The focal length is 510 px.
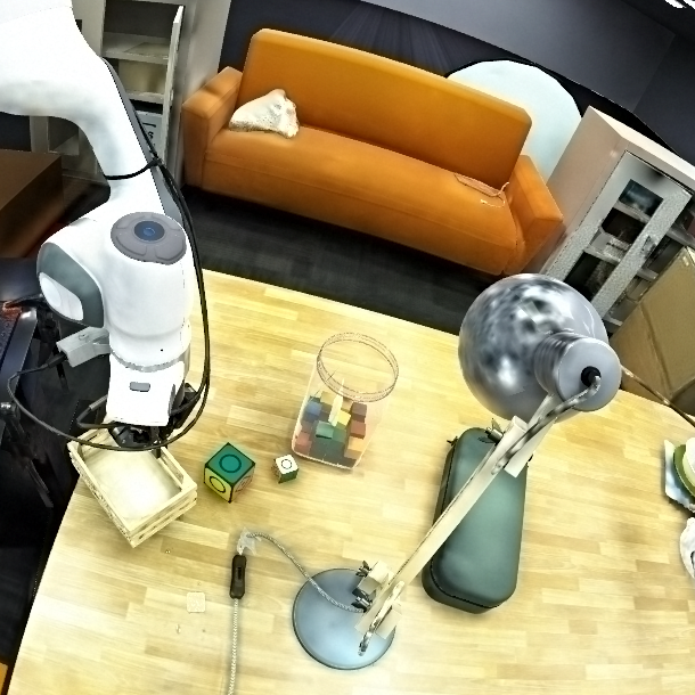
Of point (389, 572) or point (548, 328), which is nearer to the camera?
point (548, 328)

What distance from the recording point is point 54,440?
3.479 ft

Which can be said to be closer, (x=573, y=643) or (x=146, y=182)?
(x=146, y=182)

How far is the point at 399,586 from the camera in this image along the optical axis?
401 millimetres

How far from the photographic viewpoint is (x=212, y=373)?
0.879m

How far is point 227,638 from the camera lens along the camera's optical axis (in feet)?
1.891

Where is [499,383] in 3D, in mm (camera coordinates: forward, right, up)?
(433, 133, -30)

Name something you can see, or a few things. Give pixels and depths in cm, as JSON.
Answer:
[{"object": "puzzle cube", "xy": [235, 473], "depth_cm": 69.6}, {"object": "clear plastic jar", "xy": [354, 397], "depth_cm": 68.4}, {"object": "desk lamp", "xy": [506, 348], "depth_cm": 42.1}]

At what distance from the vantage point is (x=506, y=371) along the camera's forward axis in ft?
1.386

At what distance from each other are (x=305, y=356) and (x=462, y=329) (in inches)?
20.22

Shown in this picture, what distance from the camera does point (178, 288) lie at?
440mm

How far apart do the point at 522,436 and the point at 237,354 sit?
25.96 inches

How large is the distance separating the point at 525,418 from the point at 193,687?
510 mm

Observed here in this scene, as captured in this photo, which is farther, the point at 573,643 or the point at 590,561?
the point at 590,561

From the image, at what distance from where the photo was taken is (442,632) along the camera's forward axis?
0.655 m

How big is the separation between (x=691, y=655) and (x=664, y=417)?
0.651 m

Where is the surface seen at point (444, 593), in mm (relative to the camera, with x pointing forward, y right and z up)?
(653, 139, -342)

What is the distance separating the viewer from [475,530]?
70.3 centimetres
